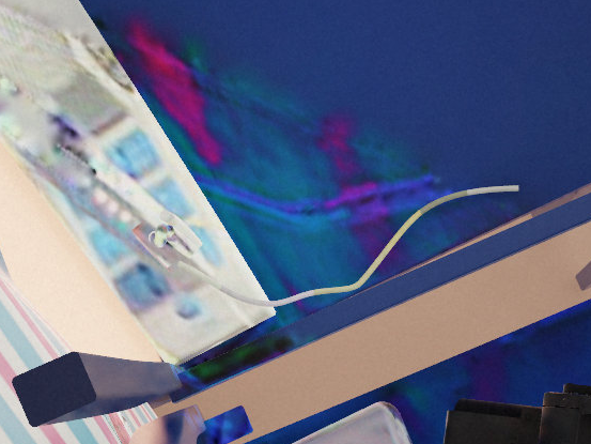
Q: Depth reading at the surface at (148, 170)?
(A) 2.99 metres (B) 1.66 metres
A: (B) 1.66 metres
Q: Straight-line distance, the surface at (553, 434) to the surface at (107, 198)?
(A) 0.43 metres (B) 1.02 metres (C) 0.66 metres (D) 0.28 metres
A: (A) 0.43 metres
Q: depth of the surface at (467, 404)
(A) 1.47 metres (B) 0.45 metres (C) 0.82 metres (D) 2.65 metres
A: (A) 1.47 metres
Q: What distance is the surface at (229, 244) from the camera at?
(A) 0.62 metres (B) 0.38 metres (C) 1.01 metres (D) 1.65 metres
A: (D) 1.65 metres
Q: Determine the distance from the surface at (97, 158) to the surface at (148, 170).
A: 0.04 metres
